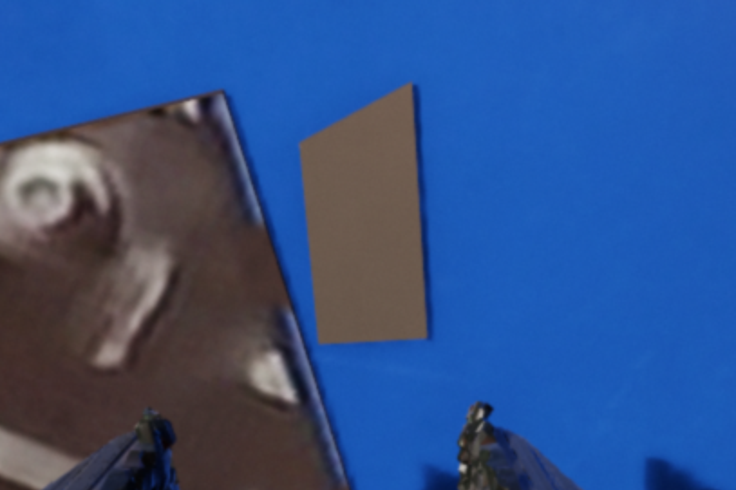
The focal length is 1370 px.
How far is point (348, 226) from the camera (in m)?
0.19
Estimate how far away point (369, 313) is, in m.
0.20
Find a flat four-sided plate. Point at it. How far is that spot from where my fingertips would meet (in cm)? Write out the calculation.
Where the fingertips would meet: at (322, 469), depth ≈ 15.3 cm
Flat four-sided plate: at (366, 290), depth ≈ 19.7 cm
Forward = object depth − fingertip depth = 19.7 − 15.3 = 4.4 cm
Right of the fingertips ≈ 0.5 cm
Down from the fingertips ≈ -1.5 cm
Total distance = √(forward² + right² + down²) = √(4.4² + 0.5² + (-1.5)²) = 4.7 cm
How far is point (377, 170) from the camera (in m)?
0.19
